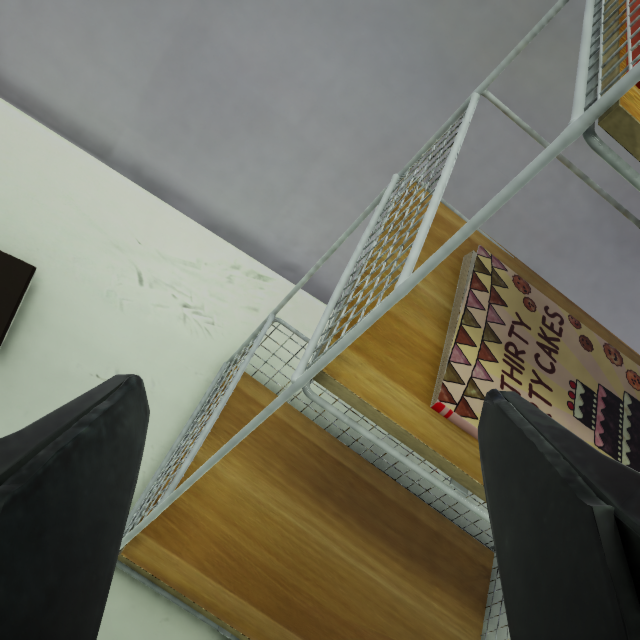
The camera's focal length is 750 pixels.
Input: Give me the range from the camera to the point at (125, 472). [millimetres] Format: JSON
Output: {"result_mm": 140}
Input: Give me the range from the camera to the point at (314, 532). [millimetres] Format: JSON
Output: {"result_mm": 580}
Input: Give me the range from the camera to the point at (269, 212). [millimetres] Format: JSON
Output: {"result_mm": 700}
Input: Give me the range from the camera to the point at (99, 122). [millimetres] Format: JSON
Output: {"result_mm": 670}
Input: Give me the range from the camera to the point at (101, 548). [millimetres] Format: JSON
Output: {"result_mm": 128}
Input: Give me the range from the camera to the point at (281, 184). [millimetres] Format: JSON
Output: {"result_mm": 675}
